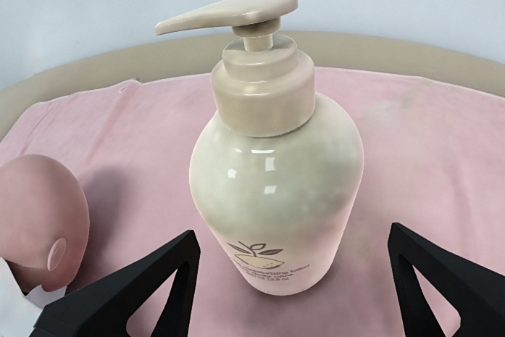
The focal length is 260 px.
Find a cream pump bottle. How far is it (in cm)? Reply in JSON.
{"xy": [255, 207], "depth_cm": 8.3}
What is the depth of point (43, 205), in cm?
12.6
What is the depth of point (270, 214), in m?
0.083
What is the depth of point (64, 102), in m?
0.374
